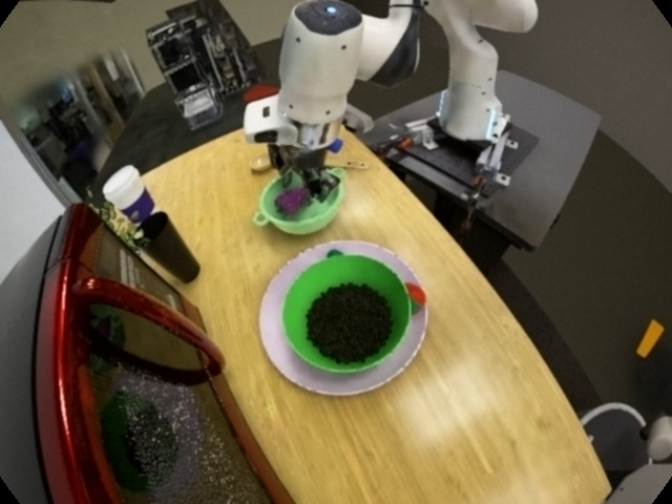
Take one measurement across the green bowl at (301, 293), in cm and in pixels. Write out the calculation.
Actual size ≈ 16.0 cm
Edges: (282, 312), (410, 312)
Size in the image = 410 - 282 = 128 px
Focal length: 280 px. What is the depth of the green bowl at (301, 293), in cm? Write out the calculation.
Depth = focal length · actual size / size in the image = 280 · 16.0 / 128 = 35.0 cm
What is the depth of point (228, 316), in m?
0.428
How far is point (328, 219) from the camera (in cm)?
48.1
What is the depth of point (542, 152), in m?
0.638
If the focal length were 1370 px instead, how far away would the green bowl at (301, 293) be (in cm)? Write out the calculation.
Depth = focal length · actual size / size in the image = 1370 · 16.0 / 128 = 171.2 cm
